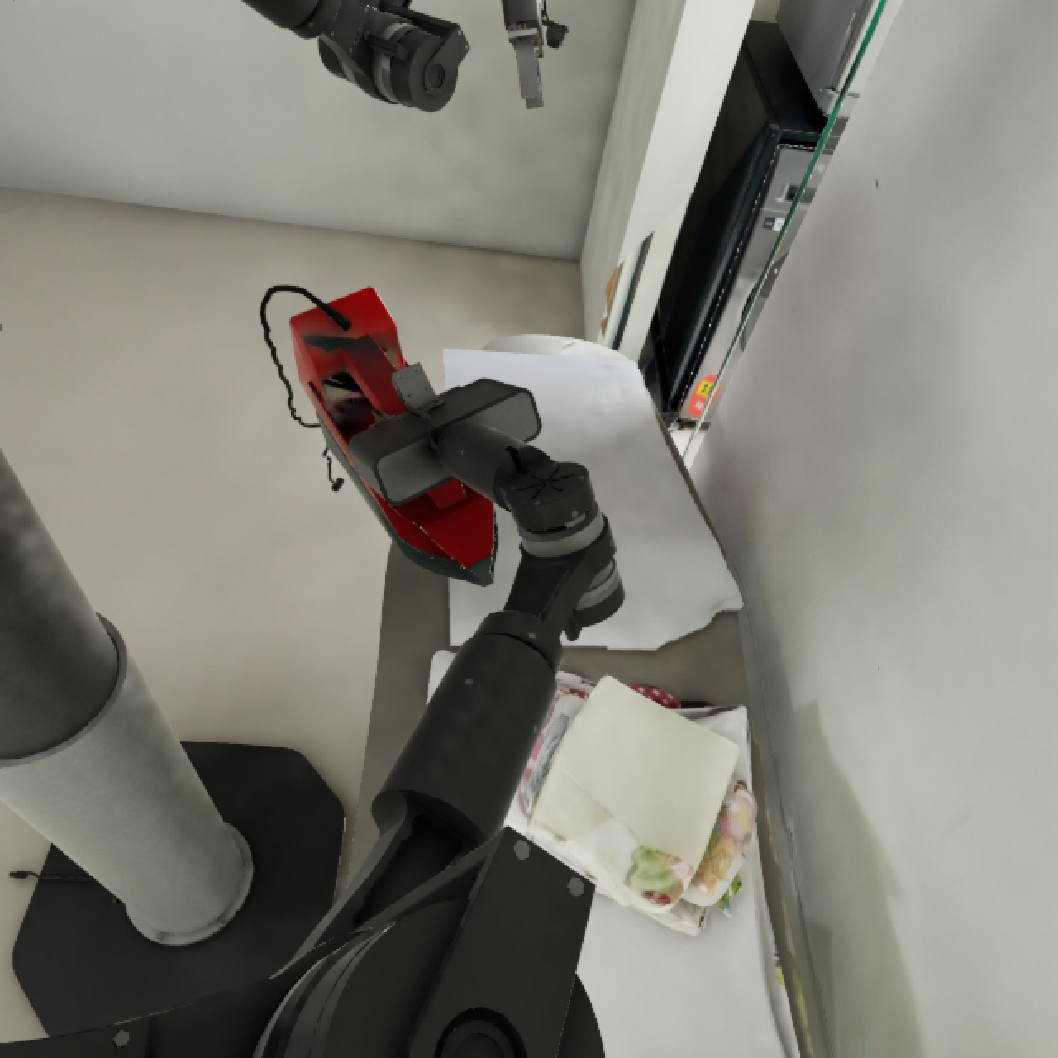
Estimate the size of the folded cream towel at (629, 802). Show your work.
Physical span ≈ 15.4 cm
Edges: (592, 872), (677, 714)
Span in pixels = √((677 − 592)² + (872 − 714)²) = 179 px
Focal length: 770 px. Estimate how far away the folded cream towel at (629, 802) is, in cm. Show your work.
Depth = focal length × physical span / span in pixels = 770 × 15.4 / 179 = 66.2 cm
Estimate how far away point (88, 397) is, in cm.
207.9
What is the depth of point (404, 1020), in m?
0.175
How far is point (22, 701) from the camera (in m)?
0.659
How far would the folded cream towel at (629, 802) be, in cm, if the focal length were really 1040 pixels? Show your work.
Depth = focal length × physical span / span in pixels = 1040 × 15.4 / 179 = 89.5 cm
